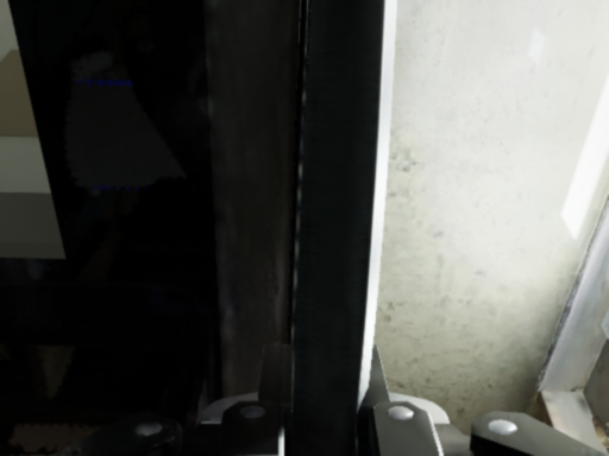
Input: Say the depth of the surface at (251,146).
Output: 0.152 meters
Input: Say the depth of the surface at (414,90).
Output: 0.555 meters
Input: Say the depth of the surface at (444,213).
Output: 0.631 meters
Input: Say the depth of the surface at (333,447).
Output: 0.137 meters
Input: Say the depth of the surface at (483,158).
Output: 0.595 meters
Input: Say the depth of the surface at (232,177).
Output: 0.155 meters
